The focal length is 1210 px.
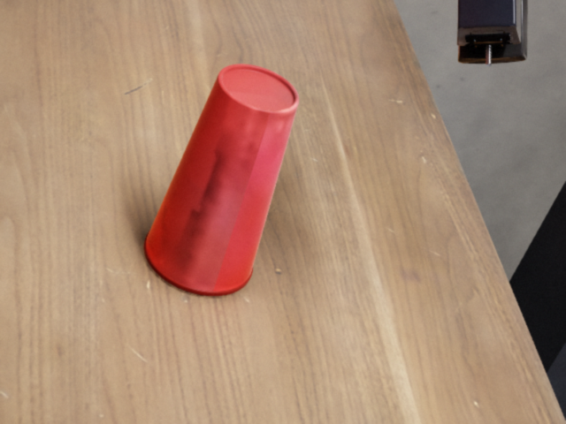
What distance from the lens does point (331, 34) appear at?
1123 mm

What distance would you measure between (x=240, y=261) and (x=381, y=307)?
11.3 centimetres

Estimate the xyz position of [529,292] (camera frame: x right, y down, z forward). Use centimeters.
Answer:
(26.8, 8.8, 131.9)

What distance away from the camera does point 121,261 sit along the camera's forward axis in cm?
77.7

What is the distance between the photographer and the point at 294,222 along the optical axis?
86.9cm

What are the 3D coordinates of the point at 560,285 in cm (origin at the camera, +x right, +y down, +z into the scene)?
(28.8, 7.7, 126.1)

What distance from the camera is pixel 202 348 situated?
0.736m

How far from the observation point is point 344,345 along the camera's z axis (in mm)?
780

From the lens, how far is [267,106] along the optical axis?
0.715 meters

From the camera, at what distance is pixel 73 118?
88.5cm

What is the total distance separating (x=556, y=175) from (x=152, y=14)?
3.149ft

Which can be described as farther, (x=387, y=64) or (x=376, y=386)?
(x=387, y=64)

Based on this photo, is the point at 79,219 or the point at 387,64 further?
the point at 387,64

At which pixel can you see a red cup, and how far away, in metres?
[248,158], 0.721 metres

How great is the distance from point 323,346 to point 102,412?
0.164 m

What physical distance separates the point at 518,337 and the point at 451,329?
0.172 ft

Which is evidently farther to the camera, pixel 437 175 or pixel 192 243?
pixel 437 175

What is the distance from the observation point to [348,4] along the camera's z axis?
1.185 metres
